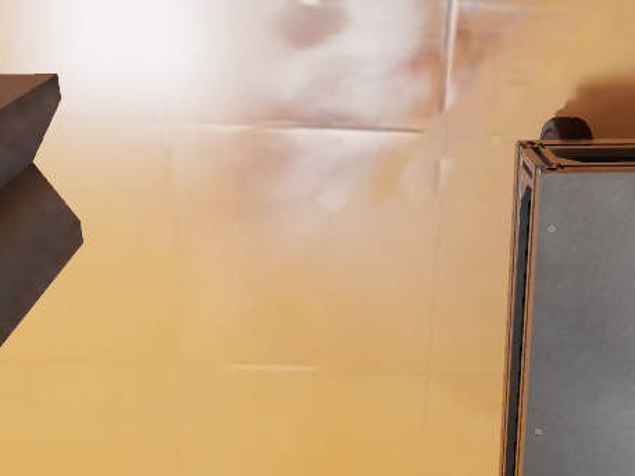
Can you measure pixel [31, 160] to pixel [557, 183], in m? 0.784 meters
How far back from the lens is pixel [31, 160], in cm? 10.3 centimeters
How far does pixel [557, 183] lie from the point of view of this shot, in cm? 83.5 centimeters
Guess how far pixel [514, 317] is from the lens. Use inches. 39.3 inches
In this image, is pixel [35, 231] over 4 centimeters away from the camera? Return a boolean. true
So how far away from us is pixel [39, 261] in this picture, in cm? 9.5 centimeters
